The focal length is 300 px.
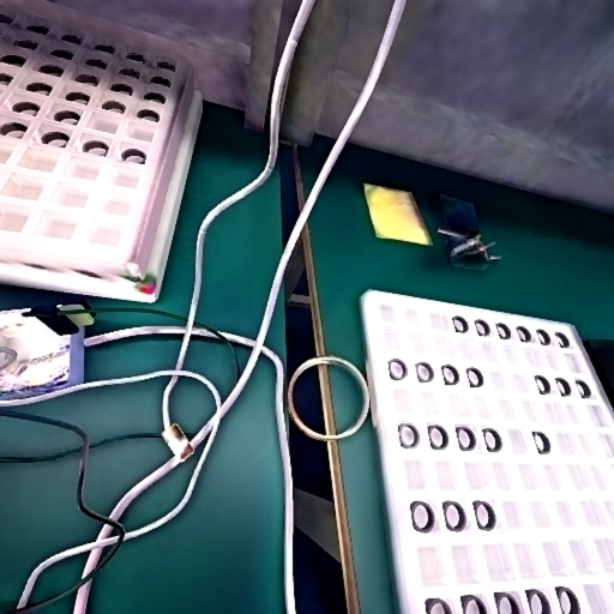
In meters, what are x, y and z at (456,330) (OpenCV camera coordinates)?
(0.193, 0.030, 0.384)

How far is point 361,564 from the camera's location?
0.873ft

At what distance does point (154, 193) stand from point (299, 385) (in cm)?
88.6

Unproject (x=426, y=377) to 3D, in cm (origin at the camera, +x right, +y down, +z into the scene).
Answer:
(14.0, 8.2, 34.9)

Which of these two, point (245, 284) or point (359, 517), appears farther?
point (245, 284)

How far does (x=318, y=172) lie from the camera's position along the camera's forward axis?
1.575 feet

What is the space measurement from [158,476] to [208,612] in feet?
0.34

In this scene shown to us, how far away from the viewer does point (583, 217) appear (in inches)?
25.66

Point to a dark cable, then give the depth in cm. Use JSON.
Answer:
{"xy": [118, 543], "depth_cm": 19.9}

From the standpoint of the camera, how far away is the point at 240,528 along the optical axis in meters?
0.25

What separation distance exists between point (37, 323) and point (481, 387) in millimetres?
459

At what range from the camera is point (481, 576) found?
0.870 feet

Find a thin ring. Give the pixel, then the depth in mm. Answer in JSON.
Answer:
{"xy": [362, 387], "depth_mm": 318}

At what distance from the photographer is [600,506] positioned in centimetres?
32.6

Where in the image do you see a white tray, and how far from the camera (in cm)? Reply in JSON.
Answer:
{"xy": [561, 498], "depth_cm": 31.7}

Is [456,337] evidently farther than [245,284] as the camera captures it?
Yes

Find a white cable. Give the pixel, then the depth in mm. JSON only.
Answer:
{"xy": [182, 372], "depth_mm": 266}

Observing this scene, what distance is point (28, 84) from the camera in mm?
322

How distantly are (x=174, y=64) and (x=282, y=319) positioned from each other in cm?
37.9

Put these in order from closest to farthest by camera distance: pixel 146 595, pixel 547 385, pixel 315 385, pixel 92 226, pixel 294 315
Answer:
pixel 146 595
pixel 92 226
pixel 547 385
pixel 315 385
pixel 294 315

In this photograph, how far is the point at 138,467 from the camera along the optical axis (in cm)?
24.9
